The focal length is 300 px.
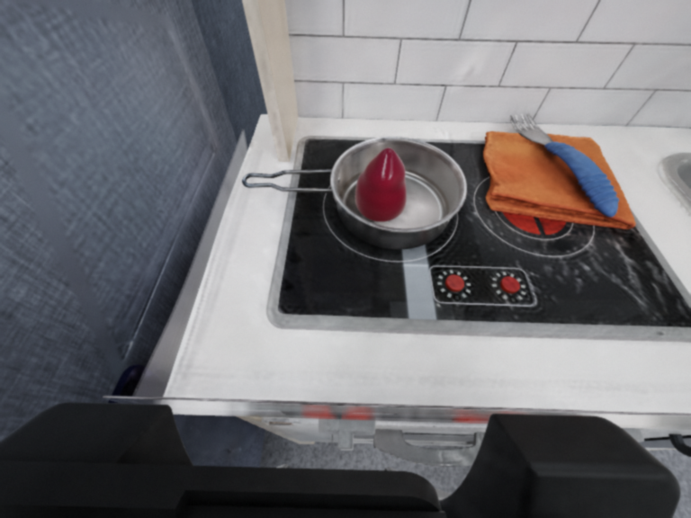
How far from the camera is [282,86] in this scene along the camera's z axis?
24.0cm

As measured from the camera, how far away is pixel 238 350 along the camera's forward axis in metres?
0.178

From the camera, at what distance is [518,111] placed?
1.002ft

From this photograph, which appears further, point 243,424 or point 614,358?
point 243,424

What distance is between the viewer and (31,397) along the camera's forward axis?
0.564 feet

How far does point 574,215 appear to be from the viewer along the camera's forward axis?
232mm

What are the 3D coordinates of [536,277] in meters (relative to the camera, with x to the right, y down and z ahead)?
(0.131, 0.013, 0.205)

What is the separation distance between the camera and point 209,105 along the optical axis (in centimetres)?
37.8

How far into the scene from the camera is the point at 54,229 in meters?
0.183

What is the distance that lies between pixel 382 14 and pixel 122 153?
0.235 metres

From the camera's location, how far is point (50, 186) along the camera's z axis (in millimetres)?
180

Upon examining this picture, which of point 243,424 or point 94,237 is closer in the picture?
point 94,237

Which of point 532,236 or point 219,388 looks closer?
point 219,388

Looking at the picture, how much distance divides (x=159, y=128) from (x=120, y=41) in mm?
67

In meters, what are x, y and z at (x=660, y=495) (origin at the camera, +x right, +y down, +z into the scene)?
(0.041, 0.030, 0.039)

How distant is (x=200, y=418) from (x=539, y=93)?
0.526 m

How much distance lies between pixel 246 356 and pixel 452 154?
24.3 centimetres
